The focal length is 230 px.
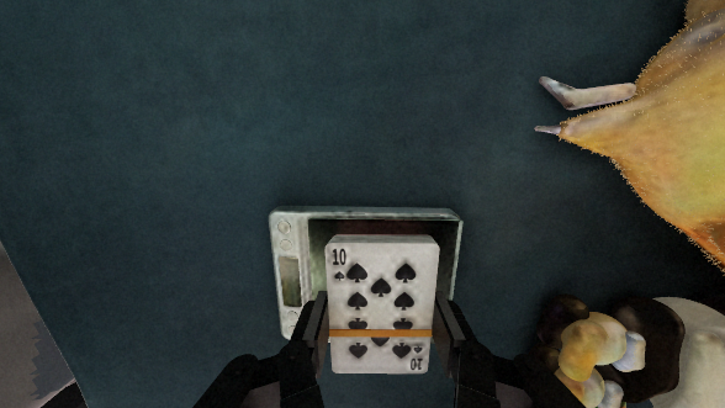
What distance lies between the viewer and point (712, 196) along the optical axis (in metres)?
0.098

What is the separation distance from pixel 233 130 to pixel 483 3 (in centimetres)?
16.5

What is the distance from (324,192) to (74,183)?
6.74 inches

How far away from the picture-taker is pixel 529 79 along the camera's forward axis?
0.139 meters

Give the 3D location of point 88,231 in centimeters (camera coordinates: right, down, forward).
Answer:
(-19.9, 2.0, 17.4)

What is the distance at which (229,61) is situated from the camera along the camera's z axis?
0.142 meters

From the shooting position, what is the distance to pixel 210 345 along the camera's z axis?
19.9cm

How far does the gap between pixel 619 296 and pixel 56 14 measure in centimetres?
41.8

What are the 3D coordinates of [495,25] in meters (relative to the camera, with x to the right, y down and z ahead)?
(0.076, -0.101, 0.133)

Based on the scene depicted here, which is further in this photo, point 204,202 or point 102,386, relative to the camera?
point 102,386

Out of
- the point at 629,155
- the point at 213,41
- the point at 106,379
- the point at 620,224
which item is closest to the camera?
the point at 629,155

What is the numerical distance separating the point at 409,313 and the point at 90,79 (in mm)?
235

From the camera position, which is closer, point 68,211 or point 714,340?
point 714,340

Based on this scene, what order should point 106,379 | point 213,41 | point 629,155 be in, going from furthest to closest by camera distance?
1. point 106,379
2. point 213,41
3. point 629,155

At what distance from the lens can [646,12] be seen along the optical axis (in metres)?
0.129

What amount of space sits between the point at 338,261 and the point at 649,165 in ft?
0.530

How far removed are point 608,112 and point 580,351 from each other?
144mm

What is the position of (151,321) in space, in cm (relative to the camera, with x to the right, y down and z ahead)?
(-17.4, 9.7, 19.4)

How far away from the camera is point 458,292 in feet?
0.586

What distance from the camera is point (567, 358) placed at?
0.145 m

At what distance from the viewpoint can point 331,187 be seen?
0.160 metres

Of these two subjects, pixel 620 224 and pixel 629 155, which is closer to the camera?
pixel 629 155

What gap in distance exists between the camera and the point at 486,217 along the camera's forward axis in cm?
16.2
